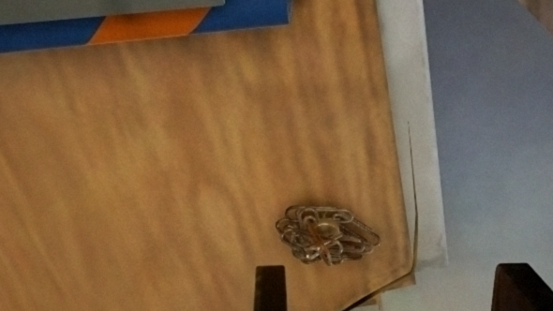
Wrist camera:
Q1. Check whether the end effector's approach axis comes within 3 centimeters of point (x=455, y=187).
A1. no

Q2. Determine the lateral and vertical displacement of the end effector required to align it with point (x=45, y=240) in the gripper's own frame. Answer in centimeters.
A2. 11.9 centimeters to the left, 2.6 centimeters down

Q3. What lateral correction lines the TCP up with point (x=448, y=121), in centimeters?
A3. 7.4 centimeters to the right

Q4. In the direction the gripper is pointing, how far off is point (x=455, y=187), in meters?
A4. 0.171 meters

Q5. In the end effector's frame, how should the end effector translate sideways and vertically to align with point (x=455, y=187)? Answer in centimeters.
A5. 6.3 centimeters to the right, 2.3 centimeters down

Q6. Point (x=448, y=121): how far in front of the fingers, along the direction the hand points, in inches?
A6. 9.4 inches

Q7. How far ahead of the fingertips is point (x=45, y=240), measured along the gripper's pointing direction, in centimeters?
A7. 9.9 centimeters

